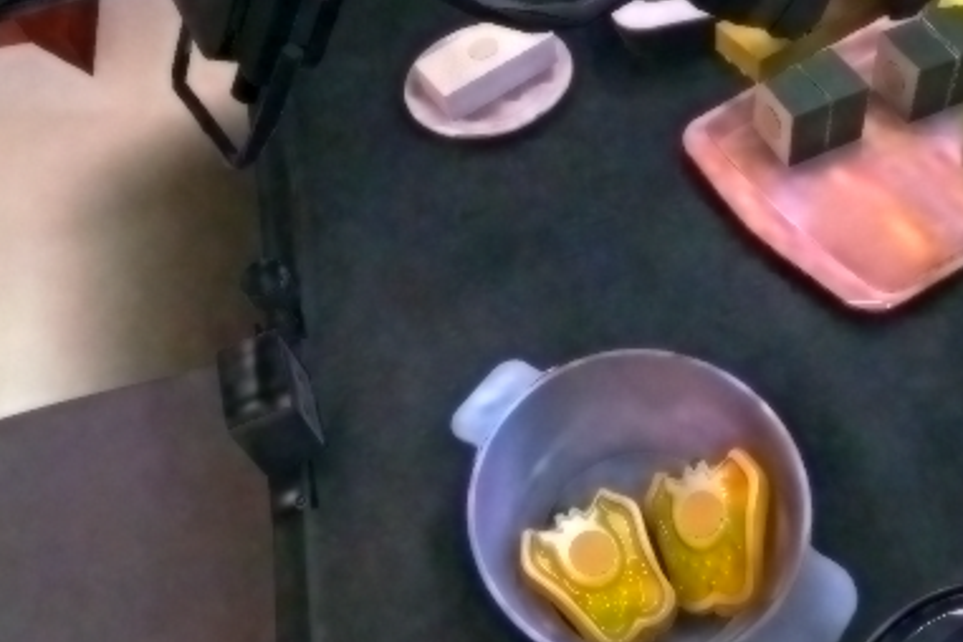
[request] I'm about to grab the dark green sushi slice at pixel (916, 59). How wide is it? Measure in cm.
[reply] Just about 4.8 centimeters.
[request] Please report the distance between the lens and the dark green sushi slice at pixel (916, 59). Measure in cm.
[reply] Somewhere near 46.1 centimeters.
